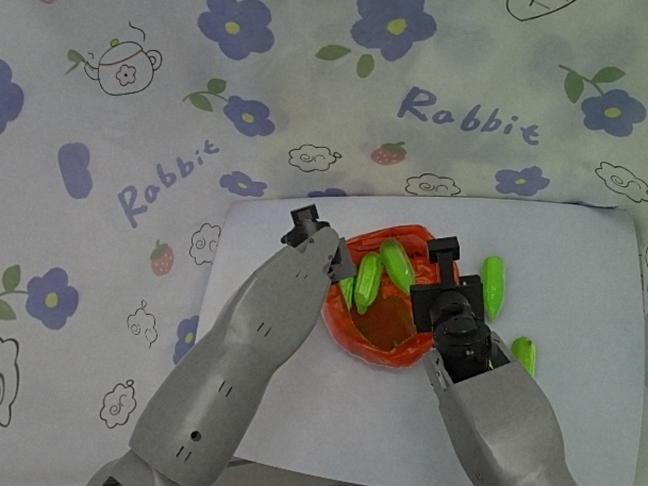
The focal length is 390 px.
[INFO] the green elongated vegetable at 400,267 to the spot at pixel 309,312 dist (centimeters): 35
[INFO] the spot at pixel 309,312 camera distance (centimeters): 42
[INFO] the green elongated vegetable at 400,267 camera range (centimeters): 73
